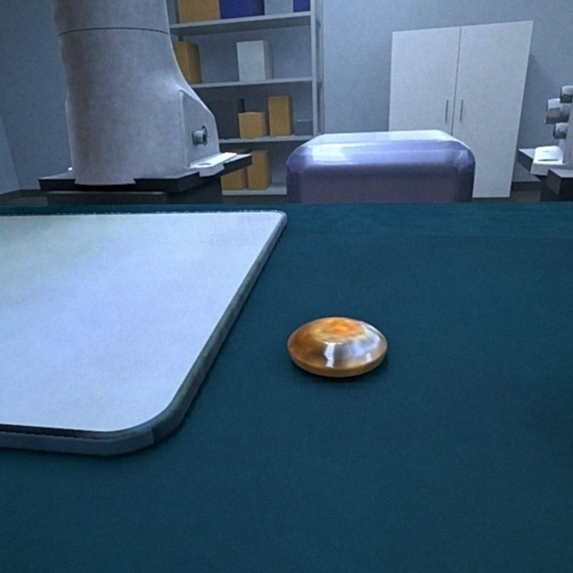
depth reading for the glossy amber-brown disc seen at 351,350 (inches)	5.0
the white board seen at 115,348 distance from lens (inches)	5.5
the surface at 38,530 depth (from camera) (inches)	3.4
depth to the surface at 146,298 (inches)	7.0
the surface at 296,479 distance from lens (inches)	3.8
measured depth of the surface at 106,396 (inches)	4.6
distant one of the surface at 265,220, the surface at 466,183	surface at 466,183
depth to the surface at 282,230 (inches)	11.1
